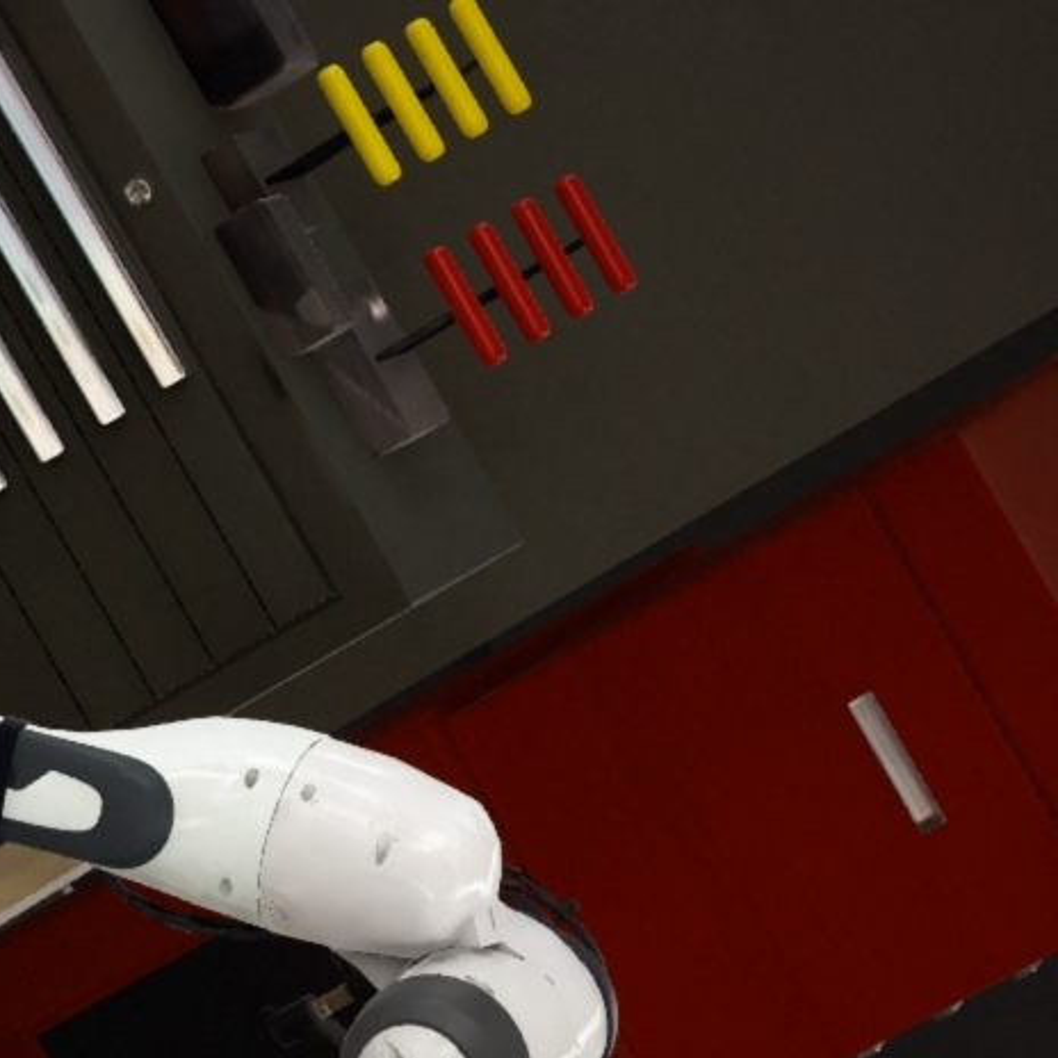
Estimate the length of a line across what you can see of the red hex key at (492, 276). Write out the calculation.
Actual size ≈ 8.8 cm
Endpoints: (467, 233), (530, 341)
Apparent size = sqrt((530 - 467)^2 + (341 - 233)^2) = 125 px
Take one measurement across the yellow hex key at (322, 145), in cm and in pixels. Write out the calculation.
Actual size ≈ 9.1 cm
Endpoints: (264, 180), (371, 118)
Apparent size = sqrt((371 - 264)^2 + (180 - 118)^2) = 124 px
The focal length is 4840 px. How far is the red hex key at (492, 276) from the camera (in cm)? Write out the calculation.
Depth = focal length * actual size / apparent size = 4840 * 8.8 / 125 = 340.7 cm
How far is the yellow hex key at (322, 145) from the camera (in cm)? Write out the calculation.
Depth = focal length * actual size / apparent size = 4840 * 9.1 / 124 = 355.2 cm
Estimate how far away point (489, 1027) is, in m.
2.50
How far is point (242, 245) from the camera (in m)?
3.36
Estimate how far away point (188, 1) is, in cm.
348.7
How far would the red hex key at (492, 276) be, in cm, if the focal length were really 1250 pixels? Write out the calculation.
Depth = focal length * actual size / apparent size = 1250 * 8.8 / 125 = 88.0 cm
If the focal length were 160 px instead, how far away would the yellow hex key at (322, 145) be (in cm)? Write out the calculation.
Depth = focal length * actual size / apparent size = 160 * 9.1 / 124 = 11.7 cm
